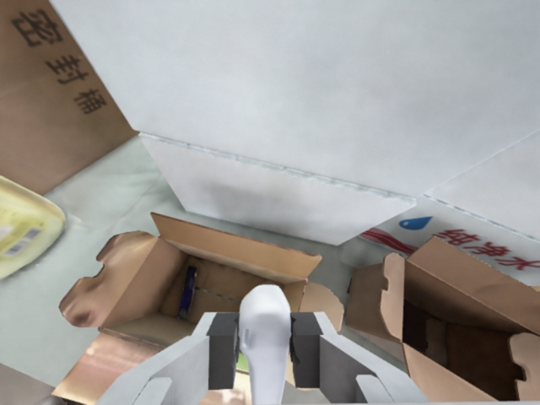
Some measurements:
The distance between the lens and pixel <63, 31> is 28.6 centimeters.
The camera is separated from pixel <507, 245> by 28.3 centimeters.
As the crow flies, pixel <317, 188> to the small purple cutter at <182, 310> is 30.3 centimeters.
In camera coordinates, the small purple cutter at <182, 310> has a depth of 32.4 centimeters.
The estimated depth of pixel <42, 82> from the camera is 29.7 centimeters.
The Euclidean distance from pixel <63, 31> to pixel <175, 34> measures 33.0 centimeters.
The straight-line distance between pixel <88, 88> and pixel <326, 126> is 44.6 centimeters.
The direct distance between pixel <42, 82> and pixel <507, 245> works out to 75.4 centimeters.
